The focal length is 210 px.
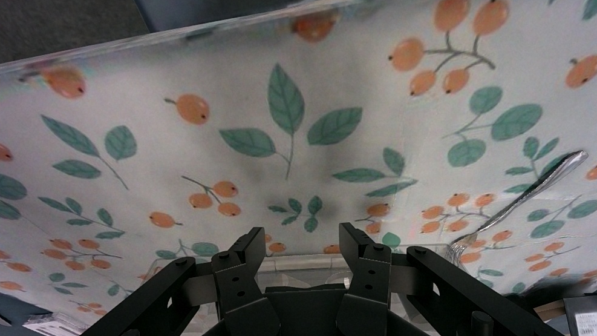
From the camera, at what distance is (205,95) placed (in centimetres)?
14.8

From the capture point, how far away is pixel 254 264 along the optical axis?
0.415 ft

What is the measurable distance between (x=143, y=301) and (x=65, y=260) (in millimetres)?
300

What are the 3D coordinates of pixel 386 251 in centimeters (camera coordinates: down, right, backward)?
(4.1, 4.3, -10.3)

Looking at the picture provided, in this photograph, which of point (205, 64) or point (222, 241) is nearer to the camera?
point (205, 64)

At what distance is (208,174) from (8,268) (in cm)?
31.2

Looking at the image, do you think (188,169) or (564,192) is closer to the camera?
(188,169)

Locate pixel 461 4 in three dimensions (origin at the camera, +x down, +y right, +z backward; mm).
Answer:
(-93, 93, -121)

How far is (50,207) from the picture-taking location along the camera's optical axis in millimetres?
207

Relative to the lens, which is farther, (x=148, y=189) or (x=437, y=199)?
(x=437, y=199)

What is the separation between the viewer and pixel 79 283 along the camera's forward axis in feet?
0.96

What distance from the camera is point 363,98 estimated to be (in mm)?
152

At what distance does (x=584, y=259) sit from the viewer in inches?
11.71

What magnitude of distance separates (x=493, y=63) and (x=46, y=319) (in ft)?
2.12

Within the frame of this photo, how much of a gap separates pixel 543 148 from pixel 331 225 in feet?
0.66

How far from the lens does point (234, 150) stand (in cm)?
17.5

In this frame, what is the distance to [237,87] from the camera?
0.14 meters
